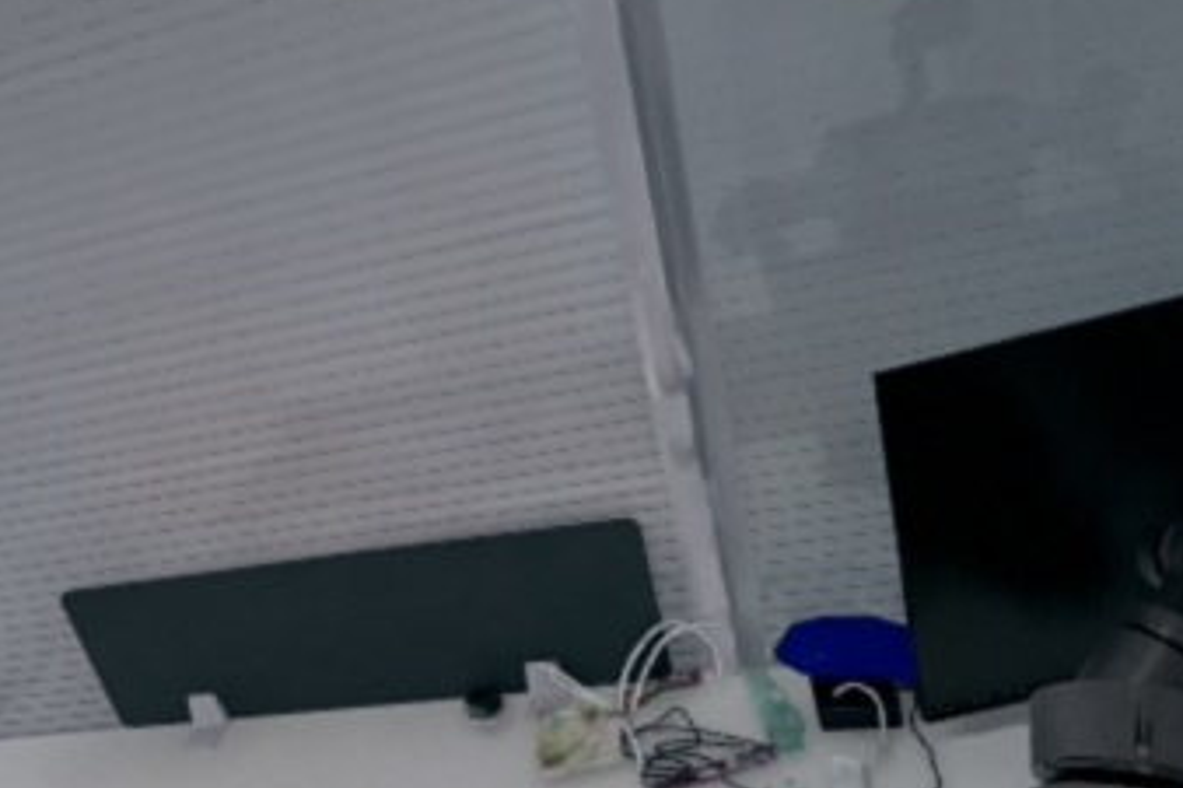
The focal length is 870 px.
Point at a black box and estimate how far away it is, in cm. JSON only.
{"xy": [852, 698], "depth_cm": 97.0}
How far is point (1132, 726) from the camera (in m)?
0.338
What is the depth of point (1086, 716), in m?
0.350
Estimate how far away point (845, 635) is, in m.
0.998
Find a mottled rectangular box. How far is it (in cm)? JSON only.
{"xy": [572, 733], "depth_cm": 103.5}
